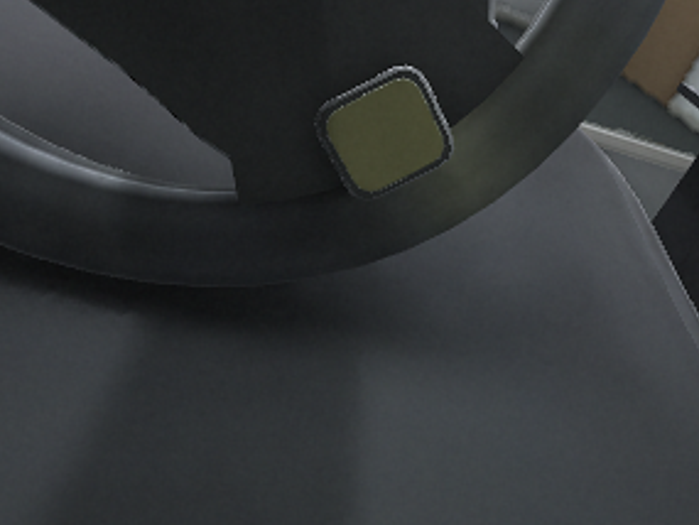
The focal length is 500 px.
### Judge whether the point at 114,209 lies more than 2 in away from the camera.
Yes.

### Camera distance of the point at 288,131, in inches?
4.3 in.

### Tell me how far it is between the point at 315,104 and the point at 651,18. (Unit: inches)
2.8 in.

